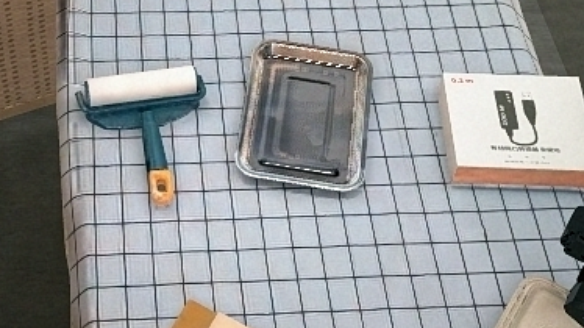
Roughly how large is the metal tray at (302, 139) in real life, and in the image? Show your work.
True size ≈ 18.4 cm
Edges: (242, 105), (368, 124)
Apparent size = sqrt((368 - 242)^2 + (124 - 105)^2) = 127 px
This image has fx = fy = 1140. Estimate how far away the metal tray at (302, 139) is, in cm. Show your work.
Distance from the camera = focal length * true size / apparent size = 1140 * 18.4 / 127 = 165.2 cm
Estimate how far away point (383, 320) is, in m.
1.479
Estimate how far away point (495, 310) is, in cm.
149.2
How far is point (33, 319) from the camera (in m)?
2.274
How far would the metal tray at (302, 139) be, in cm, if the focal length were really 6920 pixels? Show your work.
Distance from the camera = focal length * true size / apparent size = 6920 * 18.4 / 127 = 1002.6 cm
